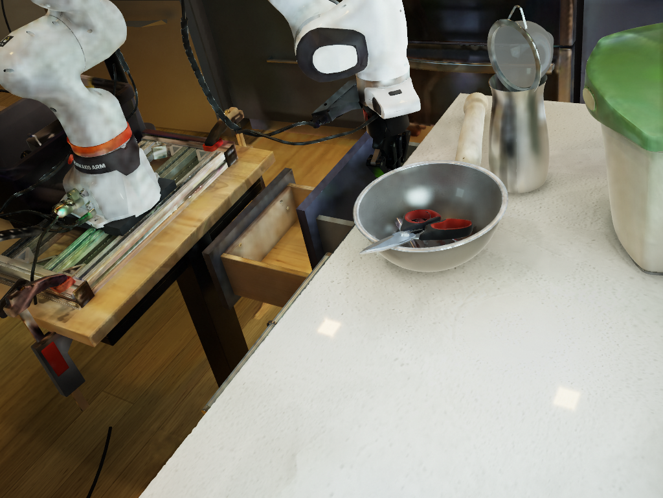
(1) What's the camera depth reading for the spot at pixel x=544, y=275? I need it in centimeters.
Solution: 87.0
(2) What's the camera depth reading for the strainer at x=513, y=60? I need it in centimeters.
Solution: 96.4
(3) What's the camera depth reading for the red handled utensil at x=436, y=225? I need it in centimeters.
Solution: 91.5
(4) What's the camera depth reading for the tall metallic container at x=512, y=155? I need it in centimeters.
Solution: 96.6
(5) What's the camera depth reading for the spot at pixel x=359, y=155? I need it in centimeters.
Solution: 127.0
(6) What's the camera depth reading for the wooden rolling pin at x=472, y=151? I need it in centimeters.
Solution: 104.4
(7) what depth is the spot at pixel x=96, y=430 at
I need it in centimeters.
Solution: 201.9
